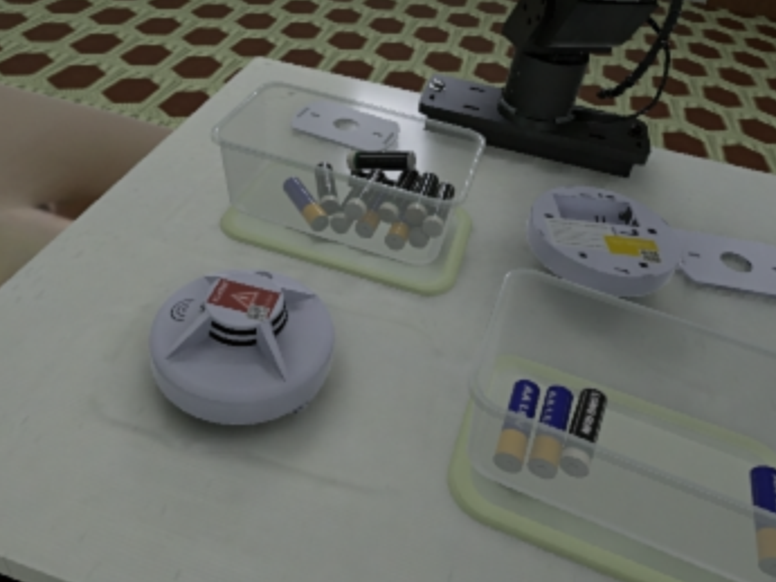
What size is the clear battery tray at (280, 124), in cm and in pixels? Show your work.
Physical span ≈ 16.9 cm
Opposite edges: (211, 128), (463, 203)
Apparent span = √((463 - 211)² + (203 - 128)²) = 263 px
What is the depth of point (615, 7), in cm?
46.3
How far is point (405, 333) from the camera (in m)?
0.385
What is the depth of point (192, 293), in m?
0.355
